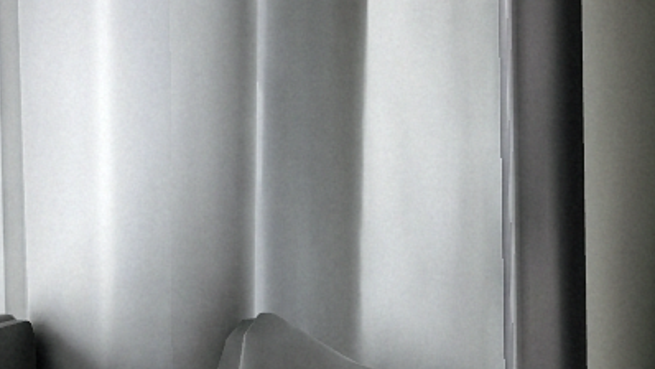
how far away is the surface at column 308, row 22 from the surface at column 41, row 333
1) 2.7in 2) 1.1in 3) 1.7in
3
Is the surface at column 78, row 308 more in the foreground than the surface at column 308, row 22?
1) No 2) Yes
2
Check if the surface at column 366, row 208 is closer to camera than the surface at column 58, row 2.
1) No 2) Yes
1
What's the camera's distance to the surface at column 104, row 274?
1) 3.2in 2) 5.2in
1
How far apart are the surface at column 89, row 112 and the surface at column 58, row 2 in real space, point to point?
0.3in
